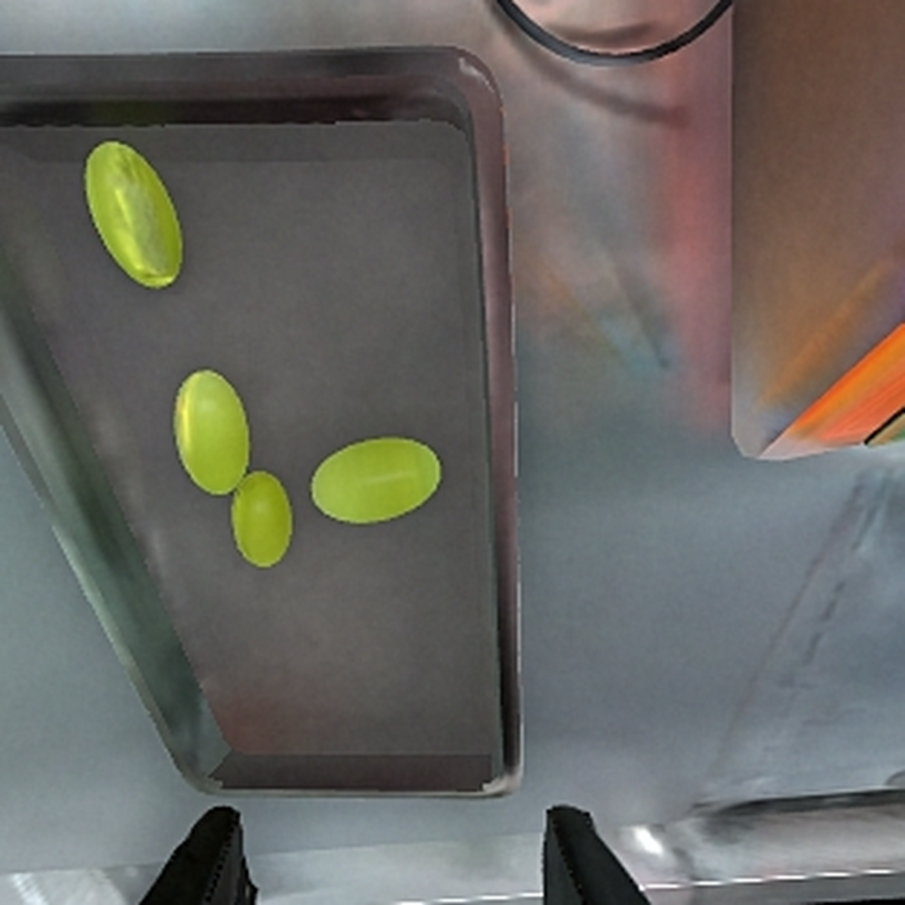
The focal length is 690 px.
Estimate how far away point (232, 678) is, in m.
0.218
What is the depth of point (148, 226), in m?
0.142
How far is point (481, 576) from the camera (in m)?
0.195
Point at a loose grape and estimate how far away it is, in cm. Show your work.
Location: (143, 215)
Opposite edges: (98, 232), (170, 196)
Span in the image = sqrt((170 - 98)^2 + (232 - 196)^2) = 80 px
Real span: about 1.7 cm
Depth = focal length * real span / span in the image = 690 * 1.7 / 80 = 14.7 cm
